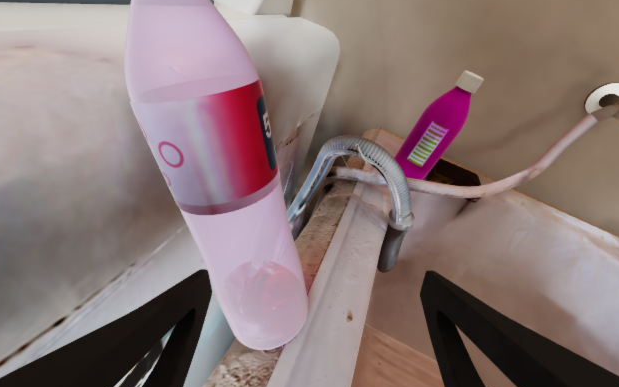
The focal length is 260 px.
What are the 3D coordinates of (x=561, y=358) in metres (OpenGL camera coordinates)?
(0.054, -0.035, -0.056)

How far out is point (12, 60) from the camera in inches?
4.67

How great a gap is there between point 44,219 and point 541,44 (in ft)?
2.057

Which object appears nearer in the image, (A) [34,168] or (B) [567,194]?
(A) [34,168]

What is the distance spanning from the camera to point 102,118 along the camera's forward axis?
124 millimetres

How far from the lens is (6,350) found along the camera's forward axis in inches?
4.82

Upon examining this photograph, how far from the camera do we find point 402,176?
30.5cm

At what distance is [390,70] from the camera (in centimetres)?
51.8

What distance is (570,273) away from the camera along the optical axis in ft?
1.624

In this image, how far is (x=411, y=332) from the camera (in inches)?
19.59

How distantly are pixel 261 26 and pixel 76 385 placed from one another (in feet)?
1.131

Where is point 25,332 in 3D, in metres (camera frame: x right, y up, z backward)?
(-0.137, -0.067, -0.127)

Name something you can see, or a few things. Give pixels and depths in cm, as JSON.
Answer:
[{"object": "grey ribbed drain hose", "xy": [348, 147], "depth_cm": 30.5}, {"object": "pale pink hose", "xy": [455, 192], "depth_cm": 38.4}, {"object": "pink plastic bottle", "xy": [238, 186], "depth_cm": 12.8}, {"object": "magenta bottle", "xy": [442, 131], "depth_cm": 39.2}]

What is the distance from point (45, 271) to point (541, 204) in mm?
712

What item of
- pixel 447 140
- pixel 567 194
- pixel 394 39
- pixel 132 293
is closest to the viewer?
pixel 132 293

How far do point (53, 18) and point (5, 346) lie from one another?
7.33 inches

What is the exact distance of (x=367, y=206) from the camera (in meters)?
0.370
